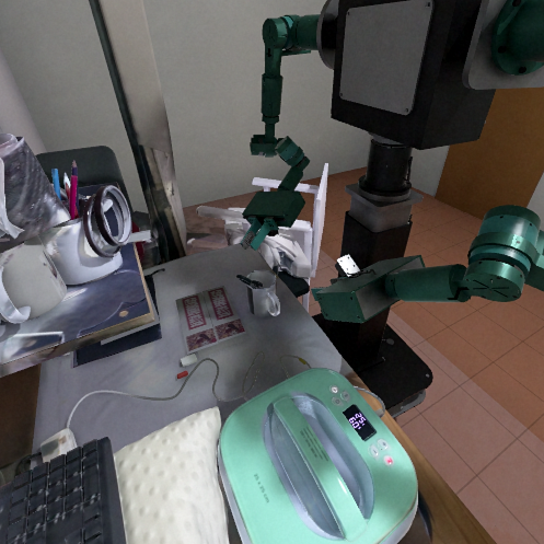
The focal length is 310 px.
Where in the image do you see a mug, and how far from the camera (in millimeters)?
[8,278], 373 millimeters

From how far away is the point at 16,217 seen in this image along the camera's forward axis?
34.7 cm

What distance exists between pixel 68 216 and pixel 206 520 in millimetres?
434

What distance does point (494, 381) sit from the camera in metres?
1.50

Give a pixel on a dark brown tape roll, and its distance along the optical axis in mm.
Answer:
[107,236], 433 mm

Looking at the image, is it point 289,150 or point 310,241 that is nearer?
point 289,150

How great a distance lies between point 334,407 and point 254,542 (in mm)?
213

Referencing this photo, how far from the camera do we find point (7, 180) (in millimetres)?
325

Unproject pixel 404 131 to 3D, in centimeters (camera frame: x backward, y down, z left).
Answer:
(-57.0, -27.7, -26.1)

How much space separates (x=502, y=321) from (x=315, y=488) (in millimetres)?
1843

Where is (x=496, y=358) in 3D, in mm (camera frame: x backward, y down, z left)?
(-1596, 448, -1183)

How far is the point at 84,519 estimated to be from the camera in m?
0.40

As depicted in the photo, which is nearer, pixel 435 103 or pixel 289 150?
pixel 435 103

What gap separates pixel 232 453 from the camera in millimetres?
503

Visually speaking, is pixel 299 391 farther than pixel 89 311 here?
Yes

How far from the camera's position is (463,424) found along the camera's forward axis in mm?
1356

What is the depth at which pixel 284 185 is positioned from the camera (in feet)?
2.67

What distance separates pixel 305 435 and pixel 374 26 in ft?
2.46

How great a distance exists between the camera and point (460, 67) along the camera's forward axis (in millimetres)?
478

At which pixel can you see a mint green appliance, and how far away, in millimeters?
[304,525], 431 millimeters
